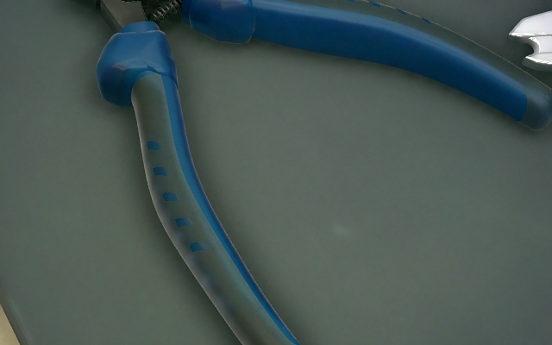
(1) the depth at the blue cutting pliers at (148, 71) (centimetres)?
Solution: 37.4cm
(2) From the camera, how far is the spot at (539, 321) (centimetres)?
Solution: 37.2cm
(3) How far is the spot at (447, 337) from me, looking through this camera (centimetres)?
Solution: 36.8cm
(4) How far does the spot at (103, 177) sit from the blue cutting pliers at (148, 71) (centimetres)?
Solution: 3.3cm
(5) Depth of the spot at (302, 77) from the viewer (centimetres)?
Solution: 40.1cm
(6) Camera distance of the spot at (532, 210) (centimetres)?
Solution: 38.6cm
